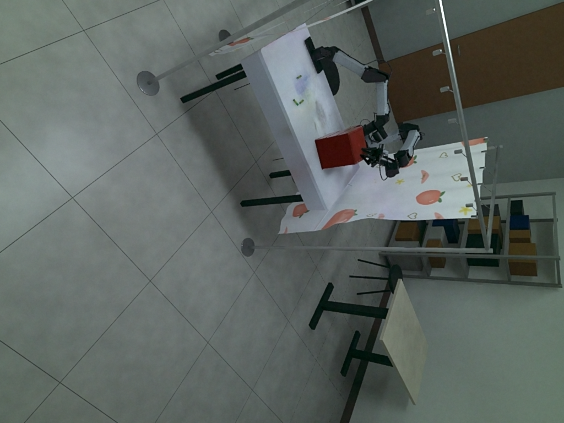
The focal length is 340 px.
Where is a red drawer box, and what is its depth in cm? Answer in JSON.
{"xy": [346, 154], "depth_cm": 189.4}
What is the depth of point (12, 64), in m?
1.496
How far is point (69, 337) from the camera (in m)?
1.607
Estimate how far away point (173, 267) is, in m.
2.057
